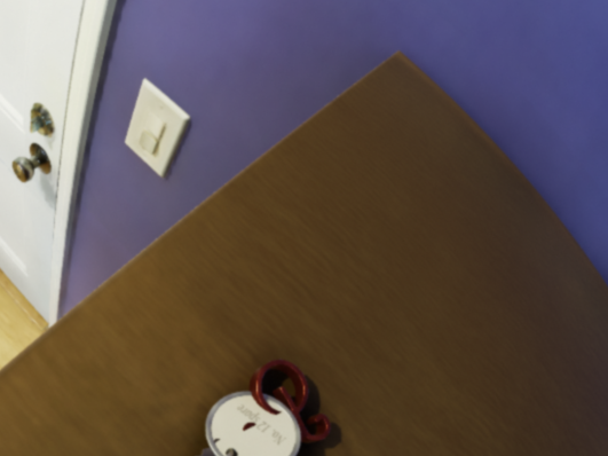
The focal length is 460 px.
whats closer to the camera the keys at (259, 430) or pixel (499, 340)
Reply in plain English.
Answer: The nearer one is the keys at (259, 430).
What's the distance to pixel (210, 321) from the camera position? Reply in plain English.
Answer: Maybe 155 mm.
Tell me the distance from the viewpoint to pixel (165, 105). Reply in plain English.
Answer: Estimated at 525 mm.
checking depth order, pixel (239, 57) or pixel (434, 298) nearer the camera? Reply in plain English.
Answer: Closer: pixel (434, 298)
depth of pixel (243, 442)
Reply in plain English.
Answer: Maybe 130 mm.
